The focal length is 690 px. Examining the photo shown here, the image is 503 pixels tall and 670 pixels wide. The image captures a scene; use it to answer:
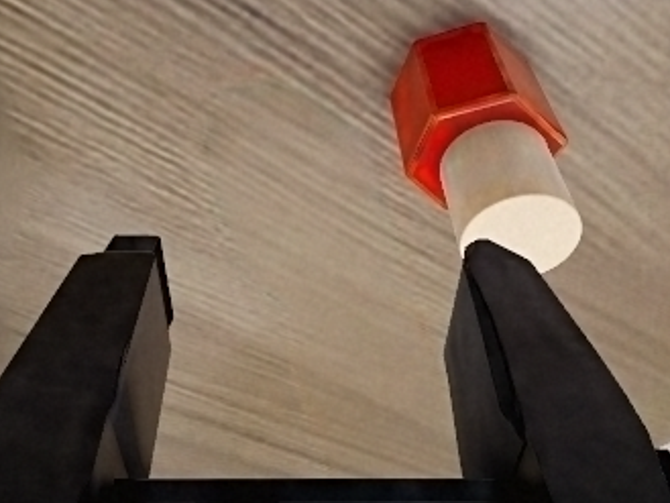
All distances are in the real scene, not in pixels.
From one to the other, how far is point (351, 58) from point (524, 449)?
0.148 metres

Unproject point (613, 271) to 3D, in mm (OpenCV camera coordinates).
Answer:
(111, 8, 285)

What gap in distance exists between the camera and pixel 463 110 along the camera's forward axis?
0.178 meters

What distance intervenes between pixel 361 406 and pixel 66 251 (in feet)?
0.533

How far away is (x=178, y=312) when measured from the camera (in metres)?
0.291

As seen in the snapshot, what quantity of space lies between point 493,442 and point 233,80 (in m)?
0.151

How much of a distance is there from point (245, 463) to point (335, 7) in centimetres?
26.6

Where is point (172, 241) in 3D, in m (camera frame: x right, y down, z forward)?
(-0.062, -0.004, 0.261)

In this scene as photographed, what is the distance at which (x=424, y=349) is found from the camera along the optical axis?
12.46 inches

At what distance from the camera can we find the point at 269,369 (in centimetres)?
32.2

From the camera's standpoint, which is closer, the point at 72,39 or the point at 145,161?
the point at 72,39

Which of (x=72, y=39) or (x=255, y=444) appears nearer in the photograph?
(x=72, y=39)

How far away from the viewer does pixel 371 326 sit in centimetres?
30.3

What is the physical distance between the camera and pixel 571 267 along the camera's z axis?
282 mm

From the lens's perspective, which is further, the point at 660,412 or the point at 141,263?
the point at 660,412

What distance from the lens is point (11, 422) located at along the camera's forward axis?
0.084 m

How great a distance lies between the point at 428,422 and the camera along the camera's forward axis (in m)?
0.360

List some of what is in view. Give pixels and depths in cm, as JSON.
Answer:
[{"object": "wooden cylinder", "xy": [495, 176], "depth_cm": 16.6}, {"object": "red hexagonal block", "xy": [434, 108], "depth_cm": 18.0}]
